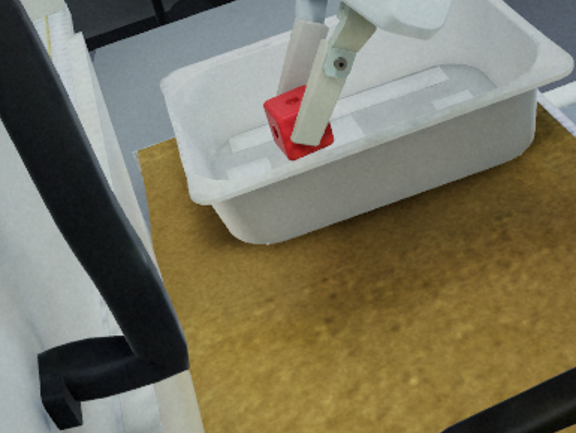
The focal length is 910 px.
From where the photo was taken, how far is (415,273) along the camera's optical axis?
0.883 meters

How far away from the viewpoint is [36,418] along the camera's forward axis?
1.169ft

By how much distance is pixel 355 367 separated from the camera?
0.809 m

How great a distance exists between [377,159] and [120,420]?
49.1 centimetres

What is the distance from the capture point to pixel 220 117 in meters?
1.130

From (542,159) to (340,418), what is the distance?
38.2 cm

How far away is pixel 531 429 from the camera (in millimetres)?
536

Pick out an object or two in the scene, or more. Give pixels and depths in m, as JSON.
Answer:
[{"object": "drawer", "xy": [509, 423], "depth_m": 0.542}, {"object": "red block", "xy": [276, 116], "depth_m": 0.572}]

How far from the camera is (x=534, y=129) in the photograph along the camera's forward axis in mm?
997

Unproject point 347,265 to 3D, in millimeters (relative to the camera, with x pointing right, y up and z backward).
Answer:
(60, -50, -914)

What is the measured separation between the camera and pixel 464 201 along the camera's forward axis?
947 mm

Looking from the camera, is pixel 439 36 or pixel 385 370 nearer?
pixel 385 370

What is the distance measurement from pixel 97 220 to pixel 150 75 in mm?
1499

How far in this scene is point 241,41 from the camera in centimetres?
180.7

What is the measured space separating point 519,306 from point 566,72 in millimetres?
250

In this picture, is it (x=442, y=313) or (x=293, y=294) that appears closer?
(x=442, y=313)

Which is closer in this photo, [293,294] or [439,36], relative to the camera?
[293,294]

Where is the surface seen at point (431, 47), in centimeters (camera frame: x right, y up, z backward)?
(18.2, 21.5, -114.7)
